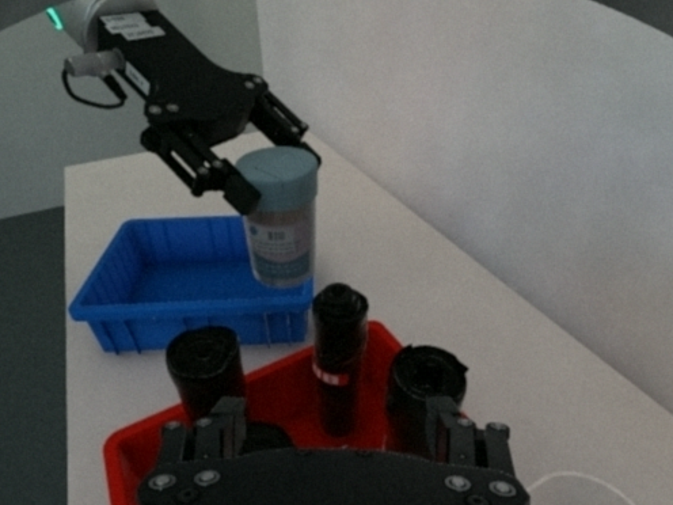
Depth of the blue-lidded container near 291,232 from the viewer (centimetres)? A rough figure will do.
It's about 26 centimetres away.
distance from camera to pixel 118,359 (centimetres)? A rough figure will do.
I'd say 48 centimetres.
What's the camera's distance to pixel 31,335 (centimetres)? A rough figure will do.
151 centimetres from the camera.
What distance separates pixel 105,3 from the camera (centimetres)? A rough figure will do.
Roughly 26 centimetres.
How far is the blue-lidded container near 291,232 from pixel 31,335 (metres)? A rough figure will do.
roughly 1.63 metres
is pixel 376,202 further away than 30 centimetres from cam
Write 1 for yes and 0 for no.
1
